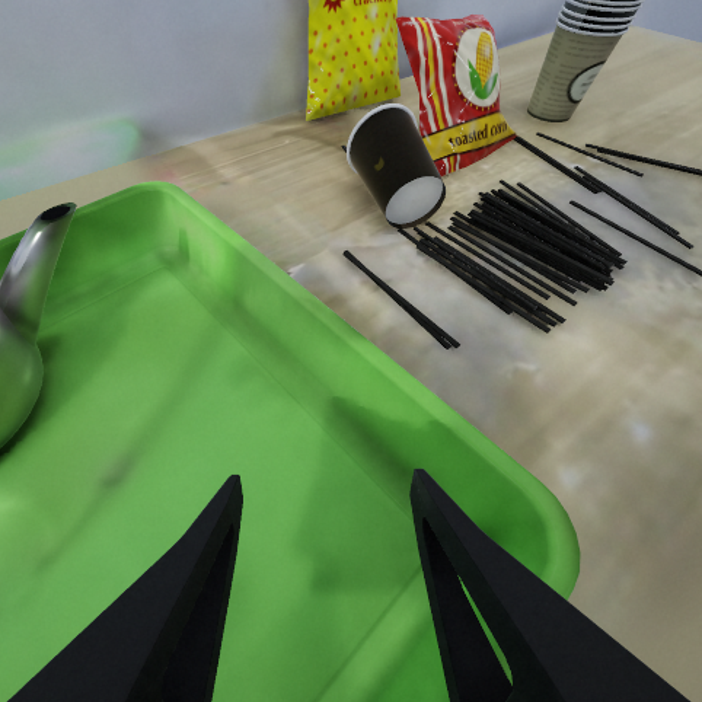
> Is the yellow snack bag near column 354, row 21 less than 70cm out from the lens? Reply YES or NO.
YES
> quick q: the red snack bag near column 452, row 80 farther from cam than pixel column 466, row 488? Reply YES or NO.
YES
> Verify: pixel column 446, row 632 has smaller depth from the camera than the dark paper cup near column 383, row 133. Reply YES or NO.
YES
